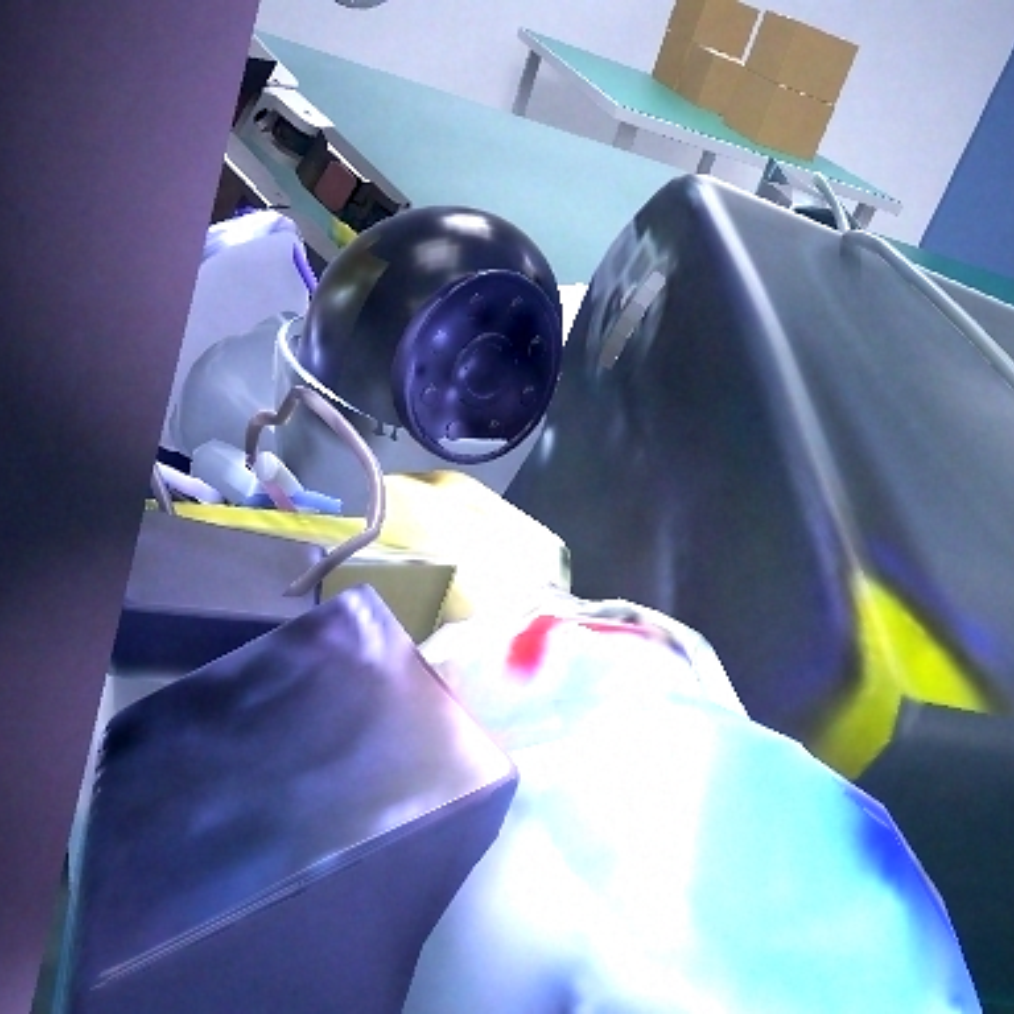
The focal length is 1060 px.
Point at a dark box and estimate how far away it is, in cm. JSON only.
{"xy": [381, 806], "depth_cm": 17.9}
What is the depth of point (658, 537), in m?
0.35
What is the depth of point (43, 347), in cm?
9.6
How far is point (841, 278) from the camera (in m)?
0.38
